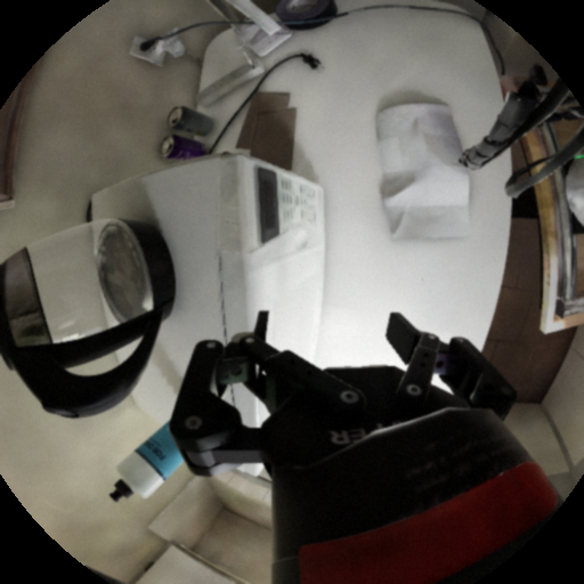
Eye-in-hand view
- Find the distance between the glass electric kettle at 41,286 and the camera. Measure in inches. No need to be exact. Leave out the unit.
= 5
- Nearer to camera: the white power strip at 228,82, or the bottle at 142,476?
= bottle
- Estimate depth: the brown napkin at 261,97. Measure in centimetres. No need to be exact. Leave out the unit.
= 44
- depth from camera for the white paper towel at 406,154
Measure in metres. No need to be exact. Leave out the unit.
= 0.37
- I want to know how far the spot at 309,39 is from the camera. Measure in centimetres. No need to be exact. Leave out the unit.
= 34
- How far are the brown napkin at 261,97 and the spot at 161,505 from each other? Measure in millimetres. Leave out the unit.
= 1322
